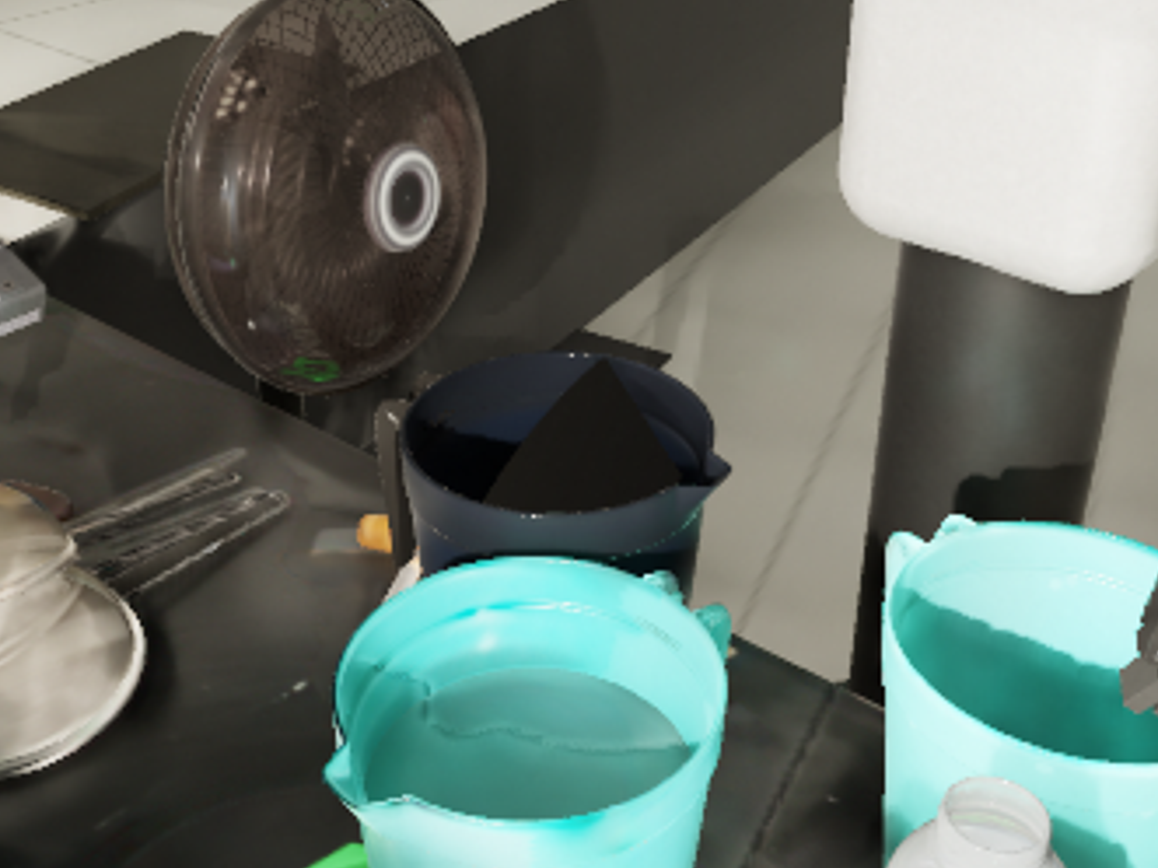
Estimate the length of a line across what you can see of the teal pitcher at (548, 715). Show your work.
True size ≈ 15.6 cm
Opposite edges: (333, 715), (724, 715)
Size in the image = 724 − 333 = 391 px
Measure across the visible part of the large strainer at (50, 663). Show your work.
True size ≈ 9.3 cm
Opposite edges: (25, 591), (80, 746)
Size in the image = √((80 − 25)² + (746 − 591)²) = 164 px
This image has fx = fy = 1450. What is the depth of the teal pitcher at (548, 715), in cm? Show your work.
Depth = focal length × true size / size in the image = 1450 × 15.6 / 391 = 57.9 cm
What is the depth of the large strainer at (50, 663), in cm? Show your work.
Depth = focal length × true size / size in the image = 1450 × 9.3 / 164 = 82.2 cm
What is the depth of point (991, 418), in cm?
81.3
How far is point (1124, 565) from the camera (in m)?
0.653
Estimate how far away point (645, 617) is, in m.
0.626
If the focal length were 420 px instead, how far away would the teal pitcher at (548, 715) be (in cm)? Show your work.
Depth = focal length × true size / size in the image = 420 × 15.6 / 391 = 16.8 cm
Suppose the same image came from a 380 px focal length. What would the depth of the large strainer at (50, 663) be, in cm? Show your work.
Depth = focal length × true size / size in the image = 380 × 9.3 / 164 = 21.5 cm
